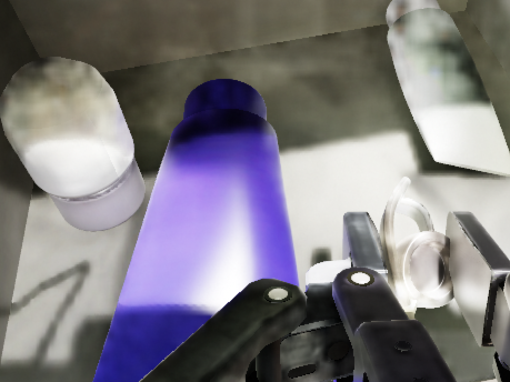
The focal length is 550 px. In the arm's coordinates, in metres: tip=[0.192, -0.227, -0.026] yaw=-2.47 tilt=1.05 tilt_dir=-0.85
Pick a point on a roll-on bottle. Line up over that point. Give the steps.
Roll-on bottle: at (58, 109)
Where the gripper would land: (395, 306)
Gap right in the image ≈ -0.113 m
Gap up in the image ≈ 0.045 m
Image right, in the arm's axes = (cos(yaw), sin(yaw)) = (cos(-2.47), sin(-2.47)) = (-0.783, -0.622)
Image up, in the arm's axes = (-sin(yaw), cos(yaw)) = (0.622, -0.783)
Move = gap right · image right + gap up · image up = -0.113 · (-0.783, -0.622) + 0.045 · (0.622, -0.783) = (0.116, 0.035) m
Target = tip + move = (0.192, -0.227) + (0.116, 0.035) = (0.308, -0.192) m
Length of the move = √(0.116² + 0.035²) = 0.121 m
Lined up before moving (within 0.02 m)? 0.121 ≥ 0.02, so no
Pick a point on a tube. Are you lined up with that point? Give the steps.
Tube: at (445, 124)
Where the gripper would land: (395, 306)
Gap right in the image ≈ 0.027 m
Gap up in the image ≈ 0.071 m
Image right, in the arm's axes = (cos(yaw), sin(yaw)) = (cos(-2.47), sin(-2.47)) = (-0.783, -0.622)
Image up, in the arm's axes = (-sin(yaw), cos(yaw)) = (0.622, -0.783)
Move = gap right · image right + gap up · image up = 0.027 · (-0.783, -0.622) + 0.071 · (0.622, -0.783) = (0.023, -0.072) m
Target = tip + move = (0.192, -0.227) + (0.023, -0.072) = (0.215, -0.299) m
Length of the move = √(0.023² + (-0.072)²) = 0.076 m
Lined up (within 0.02 m)? 0.076 ≥ 0.02, so no
